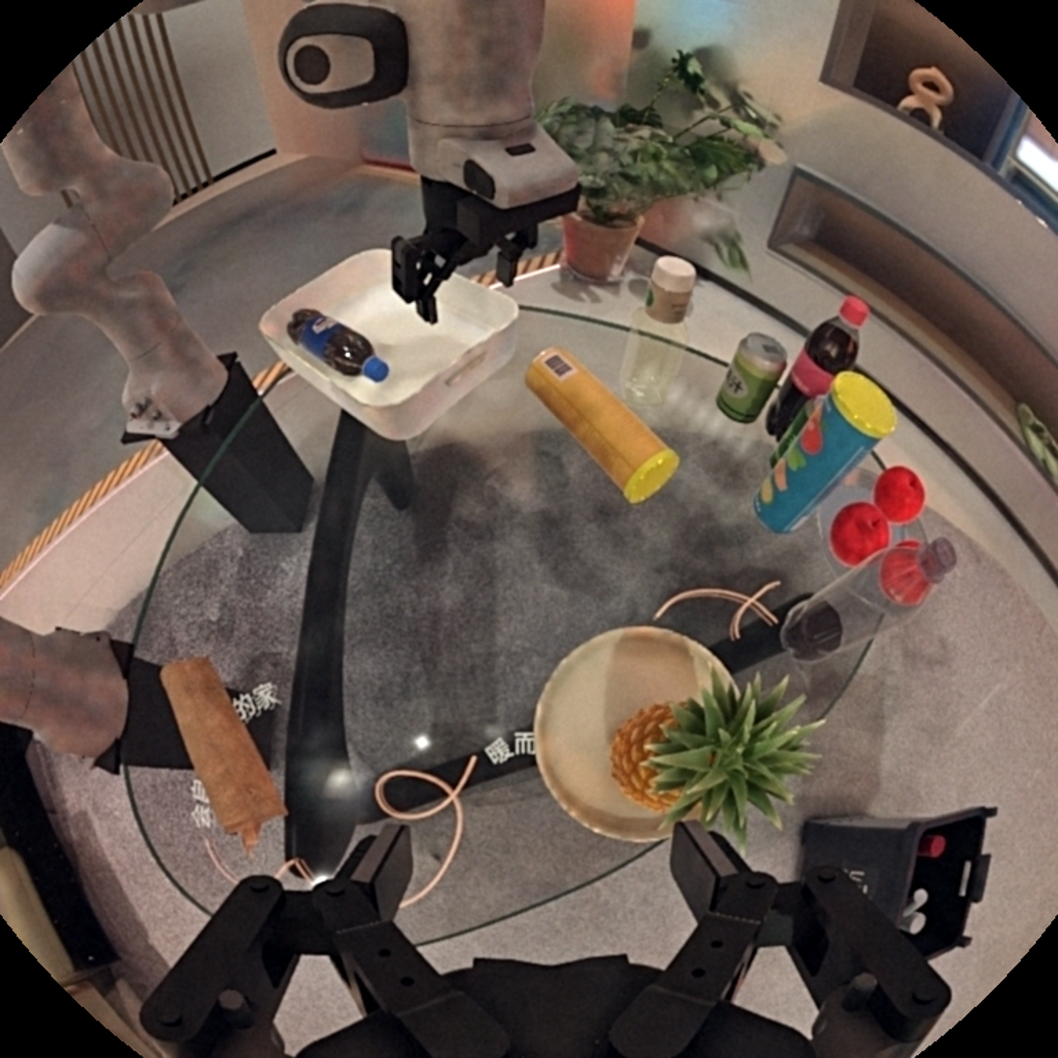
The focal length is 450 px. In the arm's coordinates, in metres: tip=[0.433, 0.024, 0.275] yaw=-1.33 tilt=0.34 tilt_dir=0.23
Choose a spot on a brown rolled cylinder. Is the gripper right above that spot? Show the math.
Brown rolled cylinder: pixel (212, 747)
Where the gripper would land: (532, 781)
Gap right in the picture ≈ -0.291 m
Gap up in the picture ≈ -0.003 m
Picture right, in the arm's axes = (cos(yaw), sin(yaw)) = (cos(-1.33), sin(-1.33)) = (0.238, -0.971)
Picture up, in the arm's axes = (-sin(yaw), cos(yaw)) = (0.971, 0.238)
Move = gap right × picture right + gap up × picture up = -0.291 × (0.238, -0.971) + (-0.003) × (0.971, 0.238) = (-0.072, 0.282) m
Goal = tip + move = (0.433, 0.024) + (-0.072, 0.282) = (0.361, 0.306) m
Length of the move = √((-0.072)² + 0.282²) = 0.291 m
Lined up (within 0.02 m)? 0.291 ≥ 0.02, so no
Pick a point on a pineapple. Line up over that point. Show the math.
Pineapple: pixel (685, 776)
Where the gripper would land: (532, 781)
Gap right in the picture ≈ 0.080 m
Gap up in the picture ≈ 0.012 m
Picture right, in the arm's axes = (cos(yaw), sin(yaw)) = (cos(-1.33), sin(-1.33)) = (0.238, -0.971)
Picture up, in the arm's axes = (-sin(yaw), cos(yaw)) = (0.971, 0.238)
Move = gap right × picture right + gap up × picture up = 0.080 × (0.238, -0.971) + 0.012 × (0.971, 0.238) = (0.031, -0.075) m
Goal = tip + move = (0.433, 0.024) + (0.031, -0.075) = (0.464, -0.051) m
Length of the move = √(0.031² + (-0.075)²) = 0.081 m
Lined up already (within 0.02 m)? 0.081 ≥ 0.02, so no
